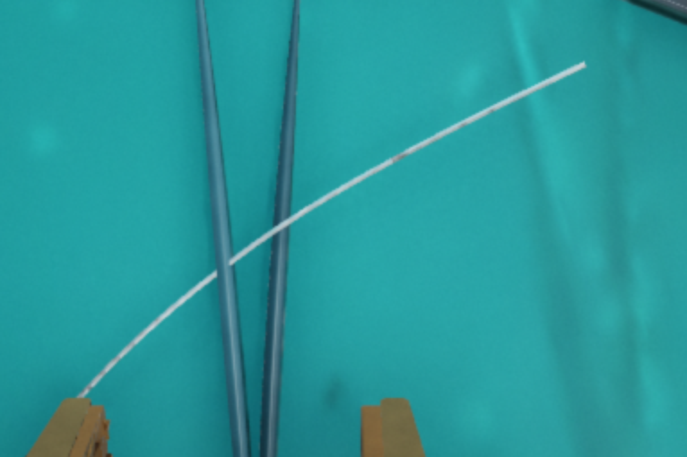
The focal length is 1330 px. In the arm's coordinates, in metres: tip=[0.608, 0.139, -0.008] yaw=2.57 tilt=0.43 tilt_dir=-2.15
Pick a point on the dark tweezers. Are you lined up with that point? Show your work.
Dark tweezers: at (226, 276)
Spot straight below the gripper: (247, 434)
Error right in the image ≈ -0.004 m
Error up in the image ≈ 0.027 m
Image right, in the arm's axes = (cos(yaw), sin(yaw)) = (cos(2.57), sin(2.57)) = (-0.841, 0.541)
Image up, in the arm's axes = (-sin(yaw), cos(yaw)) = (-0.541, -0.841)
Move = error right × image right + error up × image up = -0.004 × (-0.841, 0.541) + 0.027 × (-0.541, -0.841) = (-0.011, -0.025) m
Target = tip + move = (0.608, 0.139) + (-0.011, -0.025) = (0.597, 0.114) m
Length of the move = √((-0.011)² + (-0.025)²) = 0.027 m
Lined up (within 0.02 m)? 0.027 ≥ 0.02, so no
